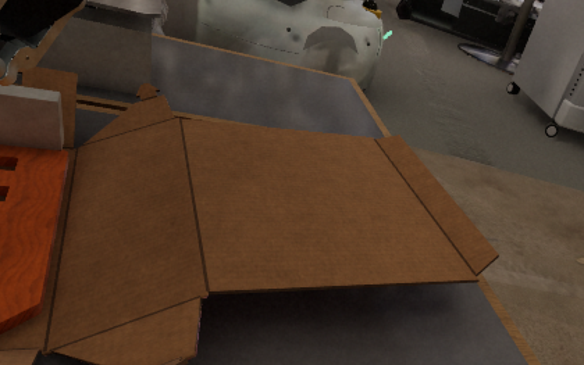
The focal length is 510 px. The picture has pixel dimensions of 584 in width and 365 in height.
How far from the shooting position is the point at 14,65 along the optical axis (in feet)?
0.885

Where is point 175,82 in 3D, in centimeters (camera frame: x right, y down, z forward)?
(-12.2, -10.7, 68.4)

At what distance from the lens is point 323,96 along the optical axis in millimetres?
771

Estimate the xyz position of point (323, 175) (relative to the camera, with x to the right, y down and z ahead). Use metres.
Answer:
(0.032, -0.002, 0.437)

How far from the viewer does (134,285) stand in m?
0.313

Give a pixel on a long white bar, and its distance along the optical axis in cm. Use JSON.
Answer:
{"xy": [3, 122], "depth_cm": 44.6}

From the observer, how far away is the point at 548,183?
136.0 centimetres

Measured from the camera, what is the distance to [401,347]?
329 mm

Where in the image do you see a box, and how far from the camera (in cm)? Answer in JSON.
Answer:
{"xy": [253, 217], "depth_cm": 36.5}

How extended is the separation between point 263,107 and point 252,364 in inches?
16.70

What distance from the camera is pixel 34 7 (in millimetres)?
262

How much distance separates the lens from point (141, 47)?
602mm

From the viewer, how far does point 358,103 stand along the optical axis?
2.563 ft

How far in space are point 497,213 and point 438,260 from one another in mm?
858
